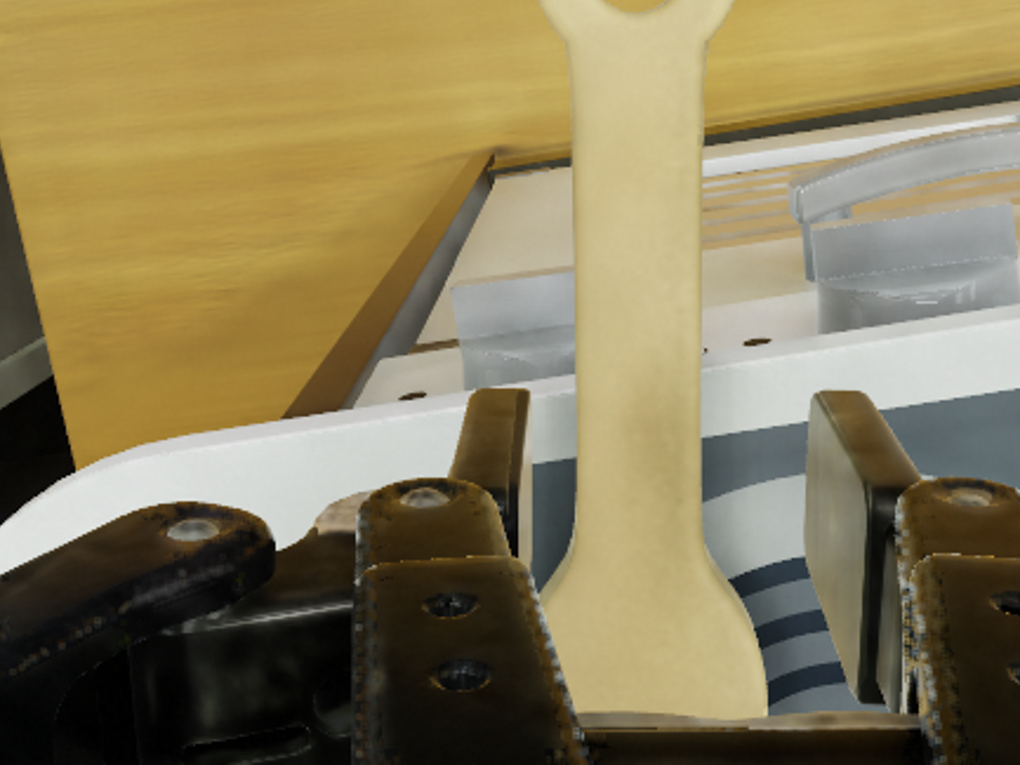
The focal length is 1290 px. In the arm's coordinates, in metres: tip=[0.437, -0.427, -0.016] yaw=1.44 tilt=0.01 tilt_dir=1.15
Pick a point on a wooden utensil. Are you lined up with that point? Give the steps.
Wooden utensil: at (665, 627)
Going straight down, the gripper lands at: (653, 390)
Gap right in the image ≈ 0.002 m
Gap up in the image ≈ -0.037 m
Image right, in the arm's axes = (cos(yaw), sin(yaw)) = (cos(1.44), sin(1.44)) = (0.130, 0.991)
Image up, in the arm's axes = (-sin(yaw), cos(yaw)) = (-0.991, 0.130)
Move = gap right · image right + gap up · image up = 0.002 · (0.130, 0.991) + (-0.037) · (-0.991, 0.130) = (0.037, -0.003) m
New position = tip + move = (0.437, -0.427) + (0.037, -0.003) = (0.474, -0.430) m
Distance to move = √(0.037² + (-0.003)²) = 0.037 m
Lined up (within 0.02 m)? 0.037 ≥ 0.02, so no
